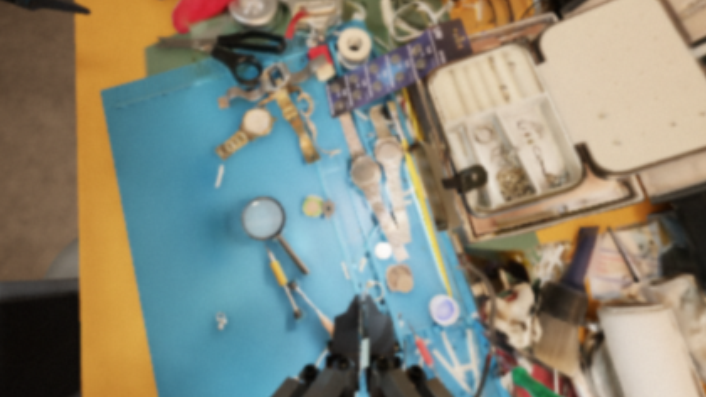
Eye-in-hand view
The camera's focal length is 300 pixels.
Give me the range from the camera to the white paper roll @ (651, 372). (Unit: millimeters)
About 281 millimetres
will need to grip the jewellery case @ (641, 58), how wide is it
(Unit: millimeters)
About 156 millimetres
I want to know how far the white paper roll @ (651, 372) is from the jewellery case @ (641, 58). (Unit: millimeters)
About 286 millimetres
